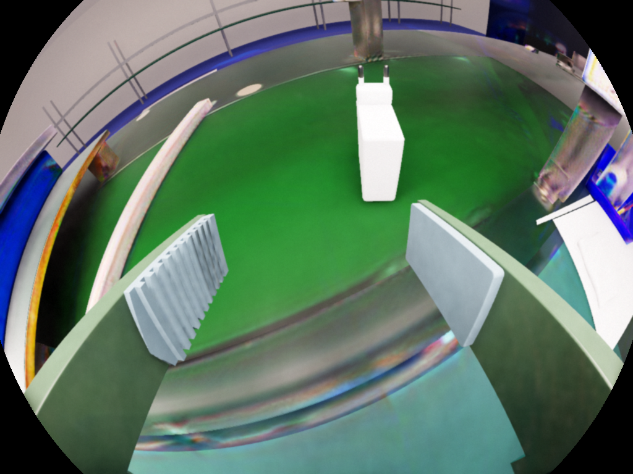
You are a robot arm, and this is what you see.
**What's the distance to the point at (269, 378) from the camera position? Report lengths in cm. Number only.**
12.0

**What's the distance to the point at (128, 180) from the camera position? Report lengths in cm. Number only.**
28.0

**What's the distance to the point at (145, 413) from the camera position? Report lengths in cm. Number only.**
2.9

